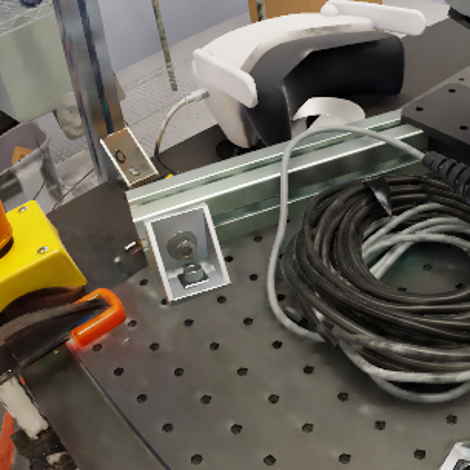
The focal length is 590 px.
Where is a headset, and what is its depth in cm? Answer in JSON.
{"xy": [241, 82], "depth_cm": 40.5}
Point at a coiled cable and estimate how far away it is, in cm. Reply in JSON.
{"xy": [447, 221], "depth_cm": 35.0}
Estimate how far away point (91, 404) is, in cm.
31.3
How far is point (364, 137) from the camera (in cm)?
39.8
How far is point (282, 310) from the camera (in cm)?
33.8
